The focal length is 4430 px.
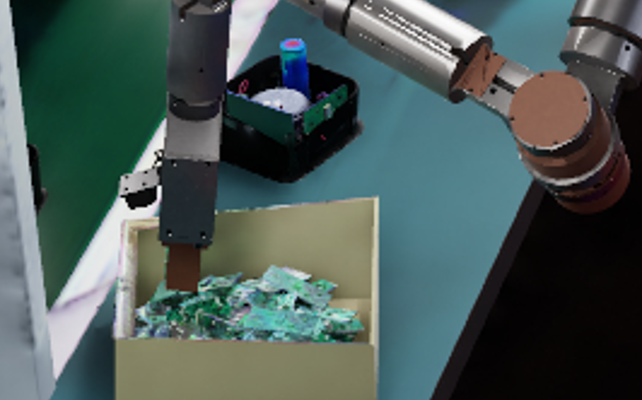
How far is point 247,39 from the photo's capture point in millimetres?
4102

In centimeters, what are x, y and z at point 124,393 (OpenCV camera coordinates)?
(-16.0, 15.8, 360.2)

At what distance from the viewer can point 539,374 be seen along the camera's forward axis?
16.187ft

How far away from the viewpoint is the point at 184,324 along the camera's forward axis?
3638 millimetres

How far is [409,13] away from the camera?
3.367m

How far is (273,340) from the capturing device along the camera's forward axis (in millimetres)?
3610

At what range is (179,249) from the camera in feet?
11.647

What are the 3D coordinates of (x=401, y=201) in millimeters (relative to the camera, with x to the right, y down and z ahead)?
(70, 1, 3862)

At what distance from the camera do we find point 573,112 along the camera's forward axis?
3.319m

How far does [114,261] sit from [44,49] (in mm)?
375

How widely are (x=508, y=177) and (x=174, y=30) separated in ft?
1.708

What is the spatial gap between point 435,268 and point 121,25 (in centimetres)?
52.1

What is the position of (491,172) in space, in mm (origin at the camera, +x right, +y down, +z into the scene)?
(149, -24, 3891)

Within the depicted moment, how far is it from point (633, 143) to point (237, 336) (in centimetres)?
175.3

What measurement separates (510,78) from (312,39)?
77.2 cm

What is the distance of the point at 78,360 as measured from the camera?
369.4 centimetres

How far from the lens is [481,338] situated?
500.0 cm

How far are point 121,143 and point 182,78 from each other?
0.507m
